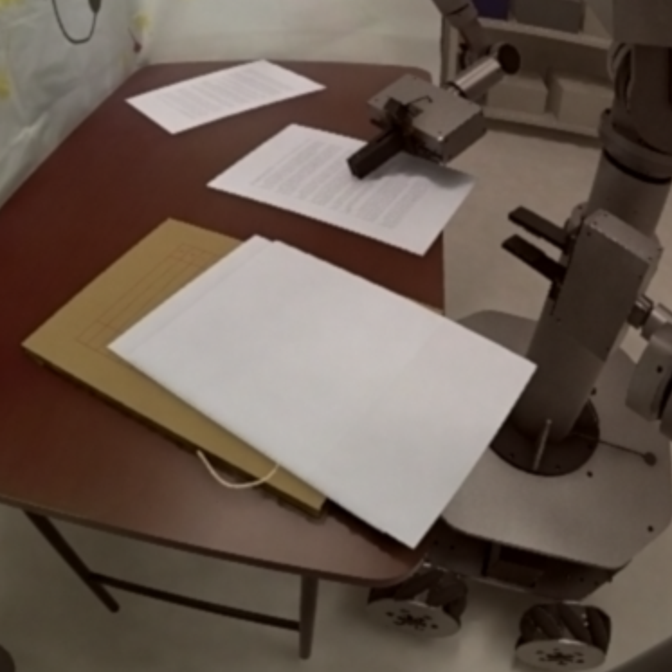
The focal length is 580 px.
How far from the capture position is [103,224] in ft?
2.183

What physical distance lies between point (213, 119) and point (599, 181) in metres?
0.580

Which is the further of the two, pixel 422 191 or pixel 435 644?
pixel 435 644

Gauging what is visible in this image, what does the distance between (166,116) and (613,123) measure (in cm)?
67.8

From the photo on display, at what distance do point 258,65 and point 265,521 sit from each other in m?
0.942

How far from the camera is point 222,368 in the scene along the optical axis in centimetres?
48.1

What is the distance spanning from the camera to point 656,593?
1078mm

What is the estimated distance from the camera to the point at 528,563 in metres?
0.903

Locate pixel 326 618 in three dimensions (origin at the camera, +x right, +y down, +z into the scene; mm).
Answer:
(0, 548, 1036)

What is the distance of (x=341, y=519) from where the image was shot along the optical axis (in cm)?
40.6

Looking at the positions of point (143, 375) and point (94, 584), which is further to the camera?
point (94, 584)

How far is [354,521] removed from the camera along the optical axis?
0.406 m

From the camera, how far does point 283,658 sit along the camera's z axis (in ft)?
3.194

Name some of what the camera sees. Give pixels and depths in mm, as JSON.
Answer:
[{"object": "brown paper file folder", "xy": [65, 346], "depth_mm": 501}]

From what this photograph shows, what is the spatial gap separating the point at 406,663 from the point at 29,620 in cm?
77.5

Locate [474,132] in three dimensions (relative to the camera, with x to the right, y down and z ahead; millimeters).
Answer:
(187, -262, 711)

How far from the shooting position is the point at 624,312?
0.567 m
